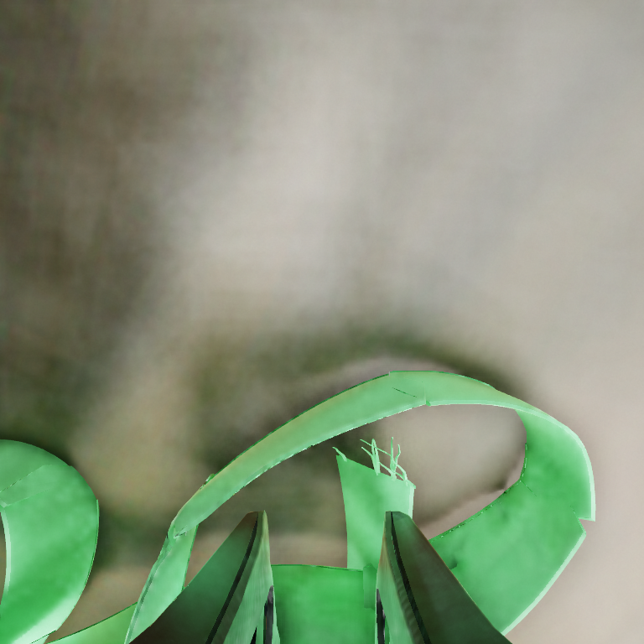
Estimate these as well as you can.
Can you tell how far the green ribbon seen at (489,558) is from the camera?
around 100 millimetres
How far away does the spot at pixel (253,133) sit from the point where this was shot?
around 86 millimetres
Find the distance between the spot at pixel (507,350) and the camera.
around 97 millimetres
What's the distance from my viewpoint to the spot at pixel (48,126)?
around 88 millimetres
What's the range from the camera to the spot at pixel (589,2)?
around 76 millimetres
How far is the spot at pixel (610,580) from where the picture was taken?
around 114 millimetres
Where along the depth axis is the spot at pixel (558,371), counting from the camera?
around 97 millimetres
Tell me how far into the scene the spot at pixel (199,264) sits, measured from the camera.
around 94 millimetres
